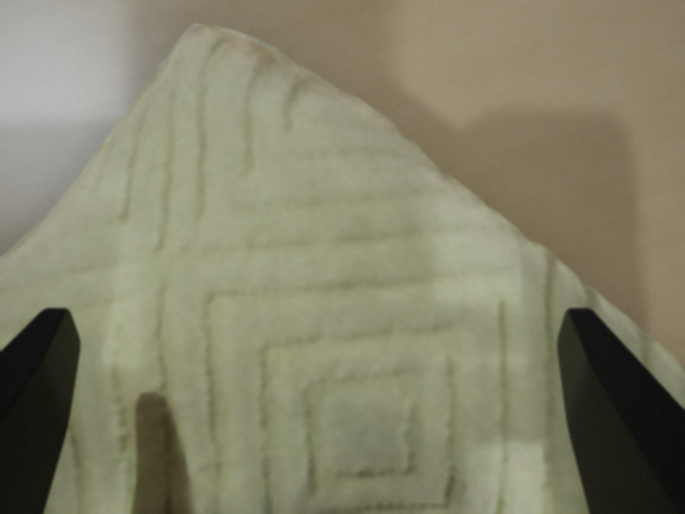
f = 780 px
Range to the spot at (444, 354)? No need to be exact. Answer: Roughly 17 cm from the viewpoint.
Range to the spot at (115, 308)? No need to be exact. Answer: Roughly 17 cm from the viewpoint.
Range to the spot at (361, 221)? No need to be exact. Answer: Roughly 17 cm from the viewpoint.
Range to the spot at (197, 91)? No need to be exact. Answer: Roughly 18 cm from the viewpoint.
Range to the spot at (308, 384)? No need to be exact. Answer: Roughly 16 cm from the viewpoint.
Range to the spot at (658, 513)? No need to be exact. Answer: Roughly 10 cm from the viewpoint.
